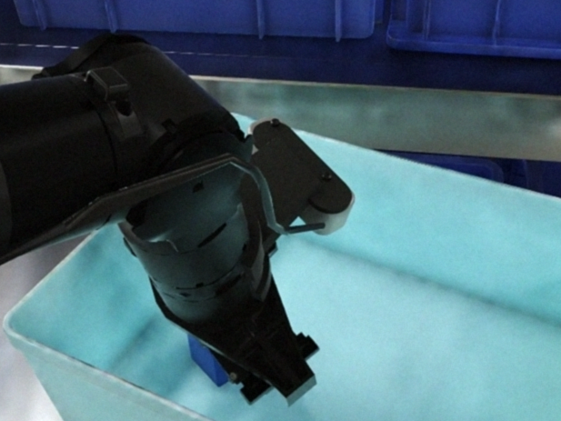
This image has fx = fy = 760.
The estimated depth of the spot at (165, 12) from the camera is 67.3 centimeters.
The estimated depth of the spot at (254, 90) from the camera is 62.1 centimeters.
The estimated depth of the spot at (334, 176) from the camera is 41.2 centimeters.
The estimated depth of the spot at (252, 99) from the camera is 62.7 centimeters.
The estimated depth of the spot at (289, 87) from the camera is 61.3 centimeters.
The estimated depth of the spot at (423, 277) from the camera is 57.1 centimeters.
